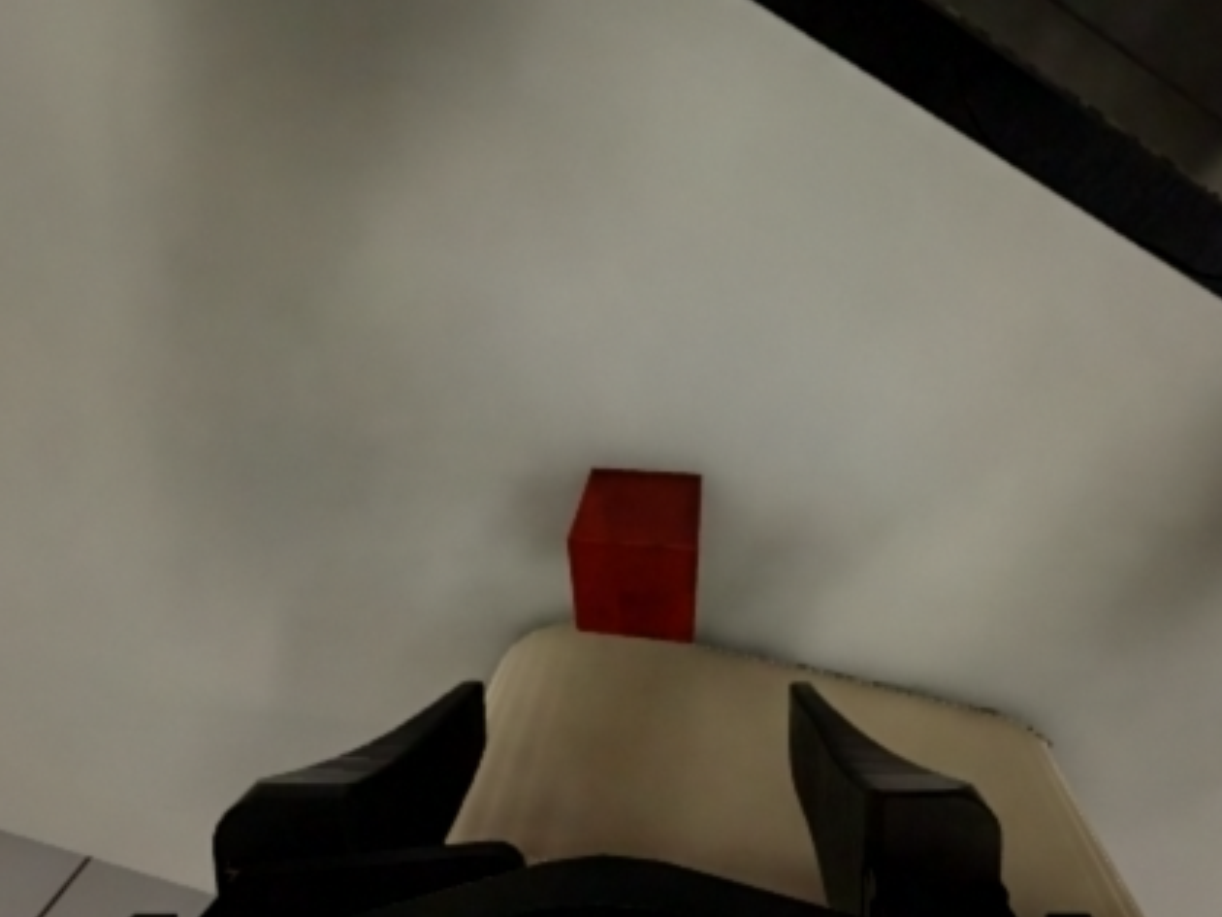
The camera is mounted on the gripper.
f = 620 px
Q1. How wide is the red block @ 629,592 from the gripper's point of view (inches)?
A1. 1.9 inches

Q2. What's the distance from my viewpoint to the red block @ 629,592 (inches)?
A2. 9.4 inches

Q3. Work out how long the red block @ 629,592 is. Give it in inches.
A3. 2.7 inches

